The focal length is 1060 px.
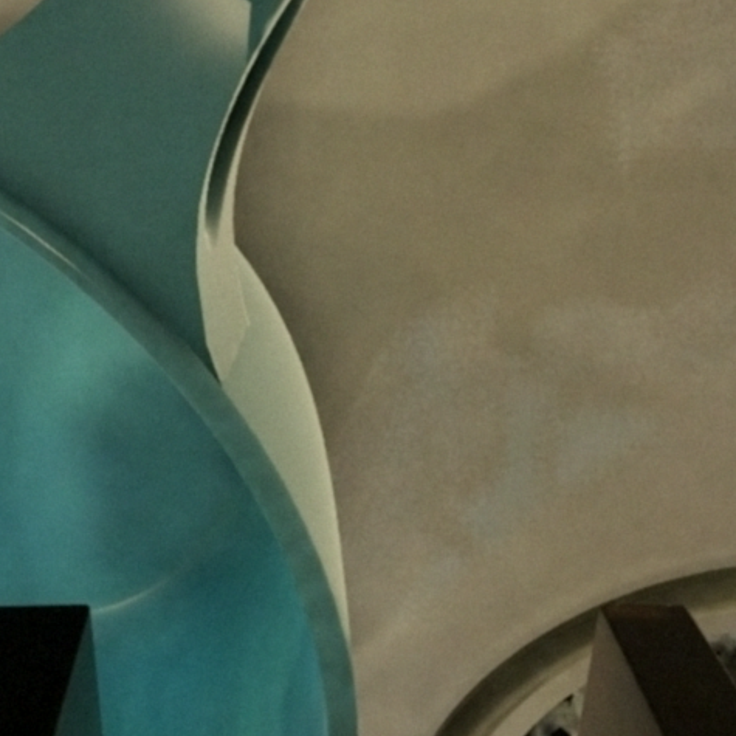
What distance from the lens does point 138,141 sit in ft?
0.202

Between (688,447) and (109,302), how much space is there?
0.094 metres

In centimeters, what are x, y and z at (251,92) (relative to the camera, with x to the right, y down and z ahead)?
(-0.9, -2.0, 7.9)

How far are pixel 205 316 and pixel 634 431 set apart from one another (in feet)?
0.275

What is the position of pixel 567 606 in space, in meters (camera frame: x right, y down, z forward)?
(0.027, 0.033, 0.148)

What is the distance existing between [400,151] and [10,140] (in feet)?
0.229

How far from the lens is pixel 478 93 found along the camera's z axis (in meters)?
0.123

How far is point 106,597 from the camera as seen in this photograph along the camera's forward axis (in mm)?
144

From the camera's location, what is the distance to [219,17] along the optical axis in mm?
59

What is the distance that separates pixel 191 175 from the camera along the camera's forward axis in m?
0.062

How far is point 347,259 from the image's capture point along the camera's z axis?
13.1cm

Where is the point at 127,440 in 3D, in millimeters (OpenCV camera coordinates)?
(-31, 9, 136)

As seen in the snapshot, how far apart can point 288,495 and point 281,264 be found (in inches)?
2.62

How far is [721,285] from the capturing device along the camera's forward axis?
130mm

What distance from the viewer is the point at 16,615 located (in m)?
0.076

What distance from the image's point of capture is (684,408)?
13.6 cm

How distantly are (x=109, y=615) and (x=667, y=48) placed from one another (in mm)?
100
